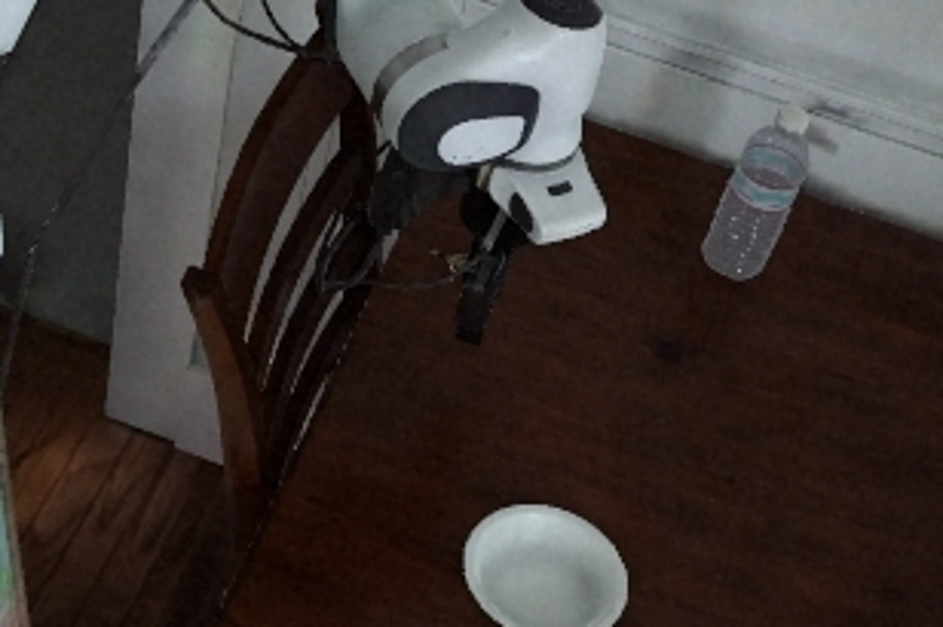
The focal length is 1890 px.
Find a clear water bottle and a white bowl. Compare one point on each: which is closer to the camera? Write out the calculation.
Clear water bottle: at (736, 252), depth ≈ 183.4 cm
White bowl: at (509, 558), depth ≈ 157.7 cm
Compare the depths: 157.7 < 183.4
Closer: white bowl
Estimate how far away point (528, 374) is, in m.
1.730
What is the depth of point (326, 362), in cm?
189.6
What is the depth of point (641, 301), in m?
1.821
